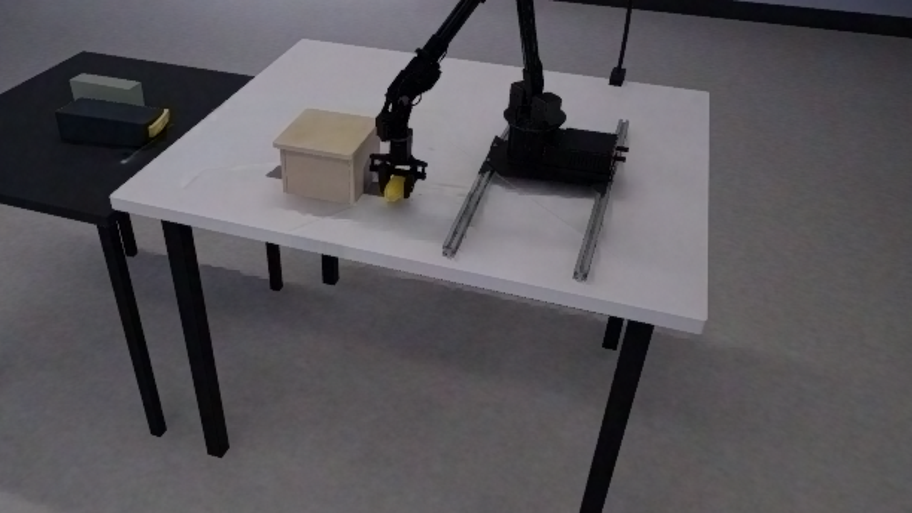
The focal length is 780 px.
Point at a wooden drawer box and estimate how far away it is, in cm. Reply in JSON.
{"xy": [316, 169], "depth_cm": 136.9}
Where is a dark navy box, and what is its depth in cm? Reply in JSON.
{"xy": [88, 117], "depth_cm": 171.0}
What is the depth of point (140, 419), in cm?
197.7
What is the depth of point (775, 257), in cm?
253.9
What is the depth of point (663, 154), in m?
1.537
